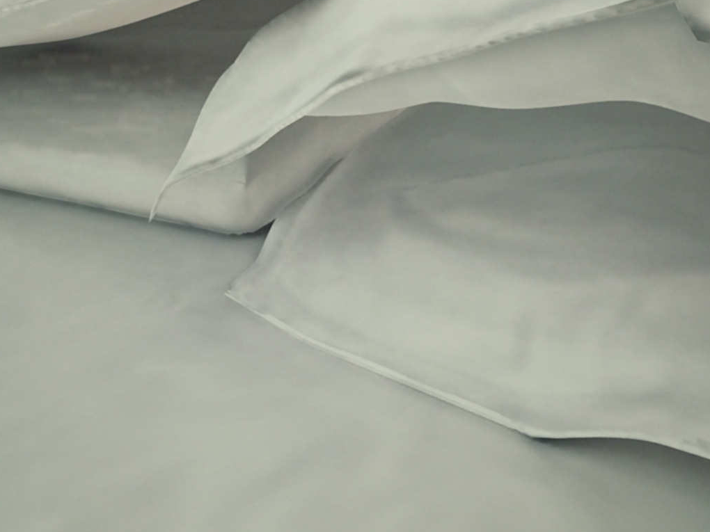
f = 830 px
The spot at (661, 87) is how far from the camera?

0.304 meters.

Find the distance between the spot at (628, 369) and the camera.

0.407 meters.

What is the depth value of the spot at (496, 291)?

0.448 meters.

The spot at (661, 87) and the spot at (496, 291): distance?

0.168 meters.

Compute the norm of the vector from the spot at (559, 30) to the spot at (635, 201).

0.153 meters.

